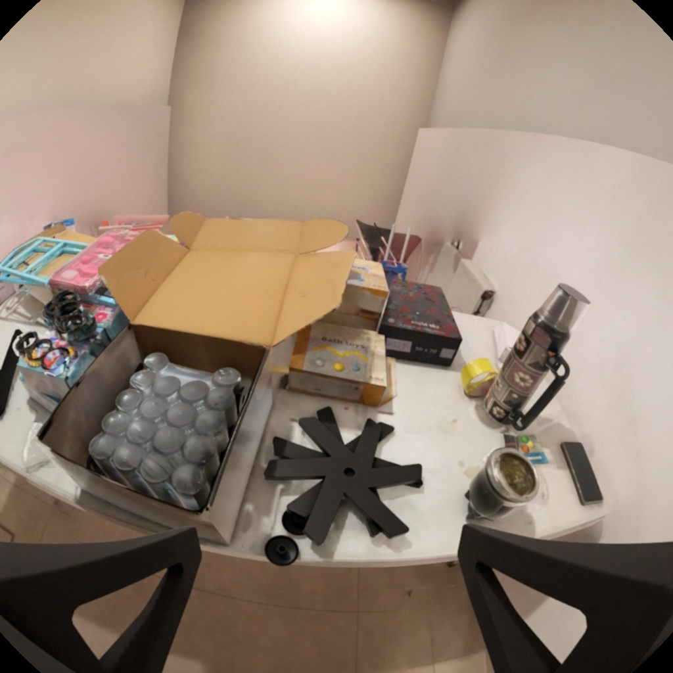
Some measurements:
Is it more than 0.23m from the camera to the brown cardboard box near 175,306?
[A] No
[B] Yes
B
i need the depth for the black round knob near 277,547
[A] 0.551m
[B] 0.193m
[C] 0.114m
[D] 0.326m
D
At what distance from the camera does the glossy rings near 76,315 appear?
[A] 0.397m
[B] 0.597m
A
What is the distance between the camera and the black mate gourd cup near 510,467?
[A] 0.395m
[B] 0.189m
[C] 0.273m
A
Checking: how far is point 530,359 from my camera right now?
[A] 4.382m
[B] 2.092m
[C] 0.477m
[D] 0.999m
C
